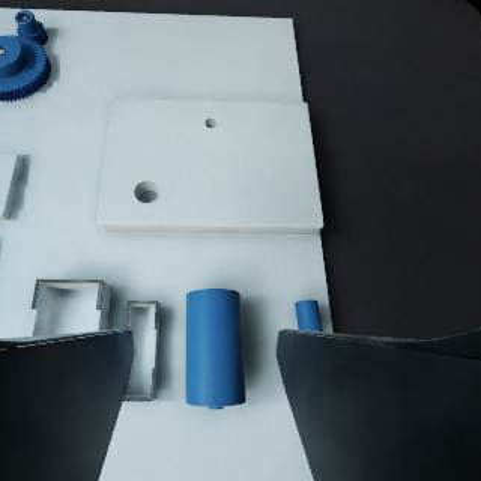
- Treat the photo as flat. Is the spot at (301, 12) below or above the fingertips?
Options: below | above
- above
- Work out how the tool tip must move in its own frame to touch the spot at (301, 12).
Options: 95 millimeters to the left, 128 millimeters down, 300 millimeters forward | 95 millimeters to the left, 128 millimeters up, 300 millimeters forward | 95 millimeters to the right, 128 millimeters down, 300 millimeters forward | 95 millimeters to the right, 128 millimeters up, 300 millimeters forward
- 95 millimeters to the right, 128 millimeters up, 300 millimeters forward
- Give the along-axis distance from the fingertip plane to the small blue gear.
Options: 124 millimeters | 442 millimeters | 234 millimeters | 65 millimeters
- 234 millimeters
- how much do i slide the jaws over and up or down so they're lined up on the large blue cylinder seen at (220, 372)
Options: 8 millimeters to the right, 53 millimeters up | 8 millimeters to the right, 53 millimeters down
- 8 millimeters to the right, 53 millimeters down
